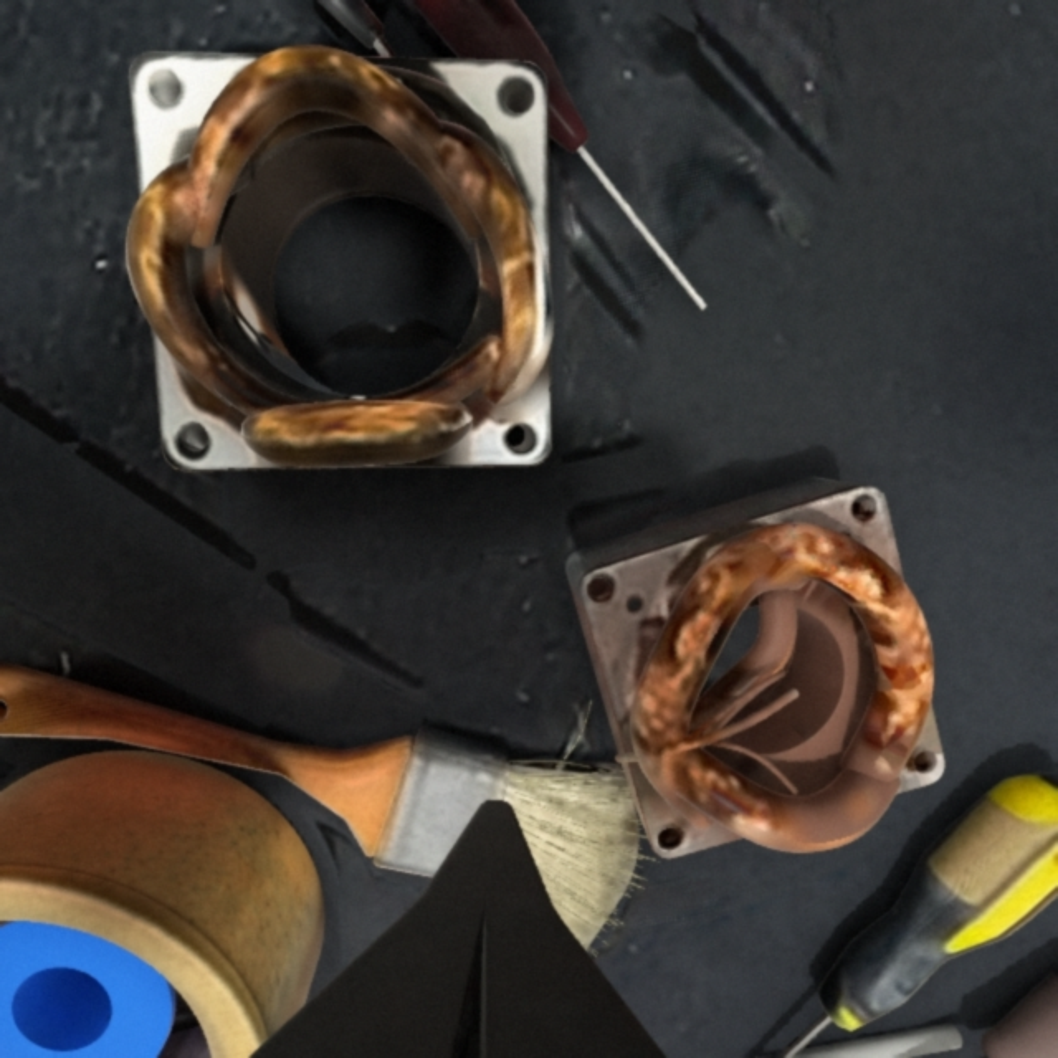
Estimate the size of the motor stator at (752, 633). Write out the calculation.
True size ≈ 8.1 cm
Edge pixels: (713, 507), (821, 851)
Size in the image = √((821 - 713)² + (851 - 507)²) = 361 px
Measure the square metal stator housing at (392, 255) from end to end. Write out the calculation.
True size ≈ 7.6 cm
Edge pixels: (125, 260), (550, 253)
Size in the image = √((550 - 125)² + (260 - 253)²) = 425 px
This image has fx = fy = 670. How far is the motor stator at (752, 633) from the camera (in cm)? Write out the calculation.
Depth = focal length × true size / size in the image = 670 × 8.1 / 361 = 15.0 cm
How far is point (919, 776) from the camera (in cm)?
16.9
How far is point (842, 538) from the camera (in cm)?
14.2
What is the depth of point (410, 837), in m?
0.182
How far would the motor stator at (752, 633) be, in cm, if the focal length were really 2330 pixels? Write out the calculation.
Depth = focal length × true size / size in the image = 2330 × 8.1 / 361 = 52.3 cm
